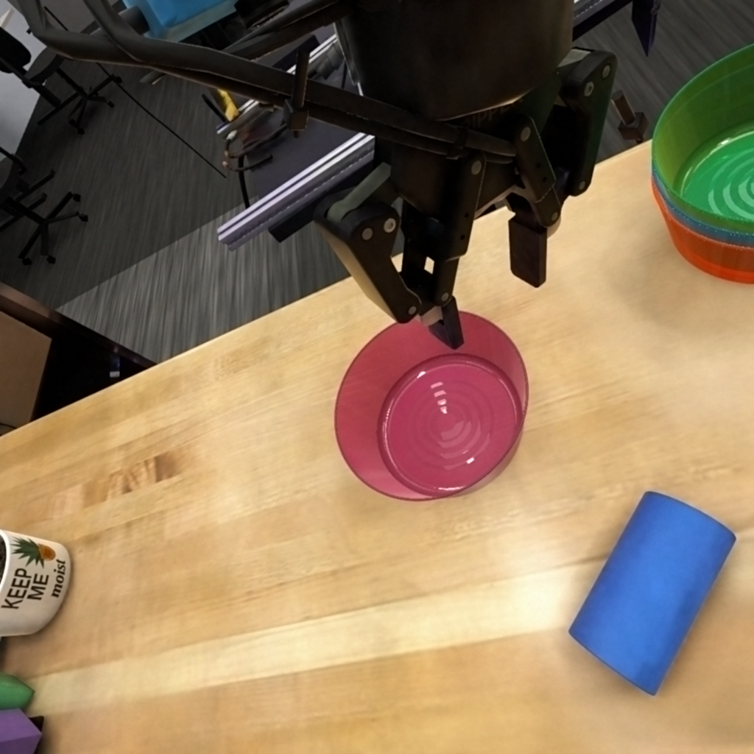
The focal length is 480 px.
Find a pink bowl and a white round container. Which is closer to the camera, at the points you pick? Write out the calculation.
Pink bowl: at (434, 456), depth ≈ 30.7 cm
White round container: at (32, 586), depth ≈ 38.1 cm
Comparison: 30.7 < 38.1
Answer: pink bowl
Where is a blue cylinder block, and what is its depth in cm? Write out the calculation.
Pixel: (631, 610)
Opposite edges: (609, 667), (695, 508)
Size in pixels = √((695 - 609)² + (667 - 508)²) = 181 px
Physical size ≈ 7.5 cm
Depth = focal length × physical size / size in pixels = 480 × 7.5 / 181 = 19.9 cm
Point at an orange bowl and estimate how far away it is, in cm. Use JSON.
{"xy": [691, 244], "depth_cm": 25.9}
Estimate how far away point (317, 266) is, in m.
2.014
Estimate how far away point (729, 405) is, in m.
0.249
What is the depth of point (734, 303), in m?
0.269
